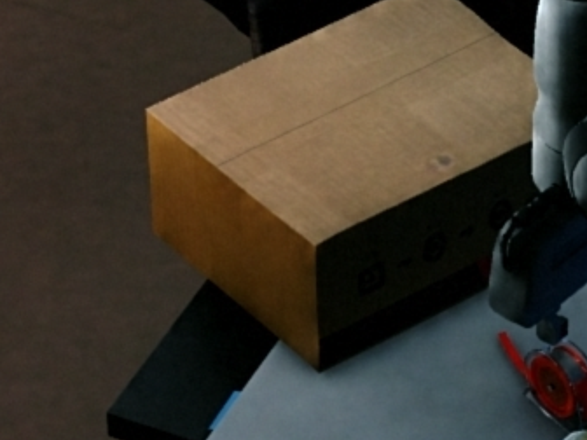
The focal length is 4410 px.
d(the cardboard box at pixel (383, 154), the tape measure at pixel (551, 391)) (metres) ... 0.23
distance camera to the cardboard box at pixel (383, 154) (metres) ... 3.41
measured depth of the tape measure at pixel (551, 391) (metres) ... 3.34
